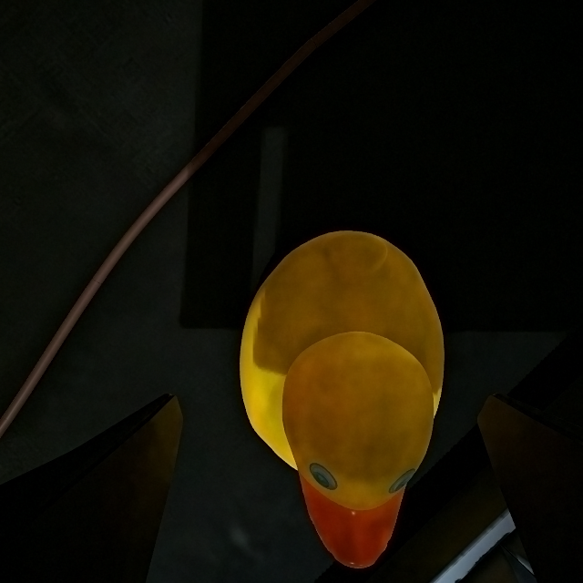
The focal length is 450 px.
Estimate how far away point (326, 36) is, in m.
0.142
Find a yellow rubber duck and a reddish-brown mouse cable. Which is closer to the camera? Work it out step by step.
Yellow rubber duck: pixel (345, 352), depth ~ 9.4 cm
Reddish-brown mouse cable: pixel (67, 327), depth ~ 14.5 cm
Depths: 9.4 < 14.5
Closer: yellow rubber duck
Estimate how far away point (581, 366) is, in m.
0.152
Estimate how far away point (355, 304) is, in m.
0.125
